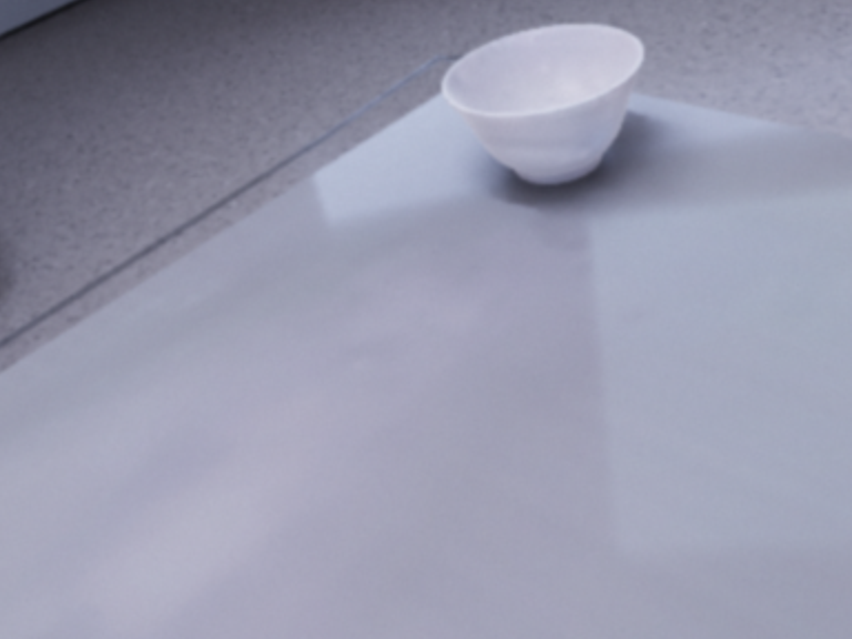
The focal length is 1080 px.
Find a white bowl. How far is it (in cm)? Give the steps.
Pixel: (540, 100)
Opposite edges: (486, 148), (625, 32)
Apparent span = √((625 - 486)² + (148 - 32)²) = 181 px
Real span ≈ 11.8 cm
Depth = focal length · real span / apparent span = 1080 · 11.8 / 181 = 70.4 cm
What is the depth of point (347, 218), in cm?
70.0
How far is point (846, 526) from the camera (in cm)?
40.9
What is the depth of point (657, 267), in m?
0.576
